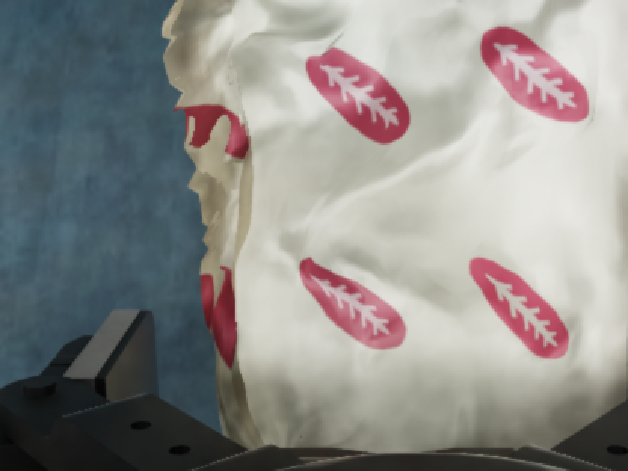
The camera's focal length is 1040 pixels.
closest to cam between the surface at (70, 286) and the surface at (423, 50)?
The surface at (423, 50).
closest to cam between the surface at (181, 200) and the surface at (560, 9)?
The surface at (560, 9).
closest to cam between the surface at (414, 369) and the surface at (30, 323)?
The surface at (414, 369).
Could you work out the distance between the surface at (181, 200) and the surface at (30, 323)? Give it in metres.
0.058 m.
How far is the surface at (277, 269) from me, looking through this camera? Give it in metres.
0.186 m.
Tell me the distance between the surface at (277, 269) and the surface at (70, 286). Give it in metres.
0.136 m.
